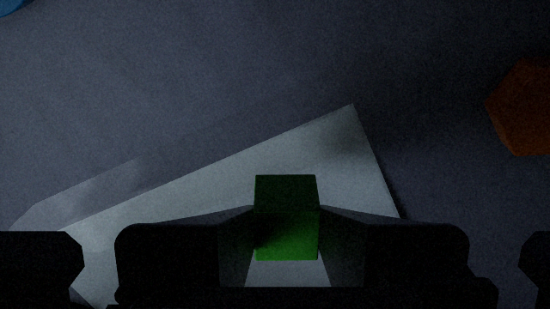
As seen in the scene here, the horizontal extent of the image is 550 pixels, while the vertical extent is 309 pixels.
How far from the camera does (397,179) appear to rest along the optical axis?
23.7 centimetres

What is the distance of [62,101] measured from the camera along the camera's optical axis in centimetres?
21.2

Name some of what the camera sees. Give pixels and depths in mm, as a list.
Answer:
- green cube (288, 214): 171 mm

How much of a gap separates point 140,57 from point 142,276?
113 mm

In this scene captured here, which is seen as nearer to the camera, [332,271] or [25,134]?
[332,271]

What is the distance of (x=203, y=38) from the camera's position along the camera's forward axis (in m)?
0.196

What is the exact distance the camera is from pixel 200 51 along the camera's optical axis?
0.654 ft

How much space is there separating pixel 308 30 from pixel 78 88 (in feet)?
0.369

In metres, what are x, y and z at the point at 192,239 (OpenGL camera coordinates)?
(-0.023, -0.024, -0.121)

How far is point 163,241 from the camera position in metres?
0.121

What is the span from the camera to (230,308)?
0.089 m

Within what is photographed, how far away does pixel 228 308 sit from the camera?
0.089 m

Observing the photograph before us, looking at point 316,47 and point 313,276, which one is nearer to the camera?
point 316,47

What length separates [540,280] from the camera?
0.101 m

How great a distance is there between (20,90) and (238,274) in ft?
0.469

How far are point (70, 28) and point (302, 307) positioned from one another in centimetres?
16.7

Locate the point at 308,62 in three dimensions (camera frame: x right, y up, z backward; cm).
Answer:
(1.5, 4.3, -20.2)

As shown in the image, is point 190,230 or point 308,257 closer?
point 190,230
